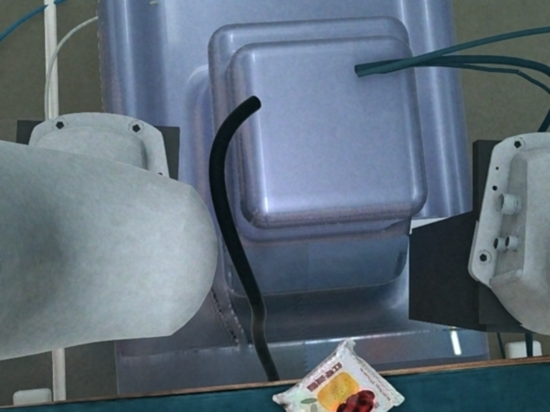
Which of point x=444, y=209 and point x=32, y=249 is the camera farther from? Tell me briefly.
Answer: The farther one is point x=444, y=209.
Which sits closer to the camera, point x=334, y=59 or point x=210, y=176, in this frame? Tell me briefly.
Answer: Point x=210, y=176 is nearer.
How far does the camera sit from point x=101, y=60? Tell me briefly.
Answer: Estimated at 1.194 m.
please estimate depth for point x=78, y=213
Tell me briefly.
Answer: The camera is 0.360 m from point x=78, y=213.
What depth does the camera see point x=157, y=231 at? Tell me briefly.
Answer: Somewhere near 0.407 m.
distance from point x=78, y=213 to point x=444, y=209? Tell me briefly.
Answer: 0.894 m
